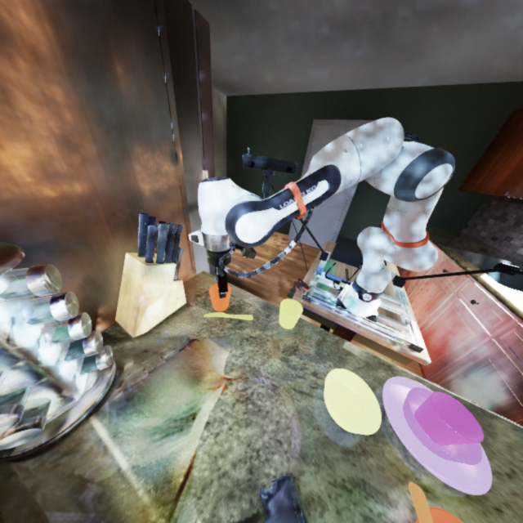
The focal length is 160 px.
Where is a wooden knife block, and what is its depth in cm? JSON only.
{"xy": [139, 289], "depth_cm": 42.8}
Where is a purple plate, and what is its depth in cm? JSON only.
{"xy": [398, 386], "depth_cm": 43.4}
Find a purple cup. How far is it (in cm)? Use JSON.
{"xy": [434, 419], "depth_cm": 32.8}
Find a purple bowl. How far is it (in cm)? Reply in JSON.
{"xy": [474, 458], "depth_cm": 30.5}
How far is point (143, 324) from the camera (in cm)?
46.3
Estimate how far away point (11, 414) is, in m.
0.23
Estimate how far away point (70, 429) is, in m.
0.30
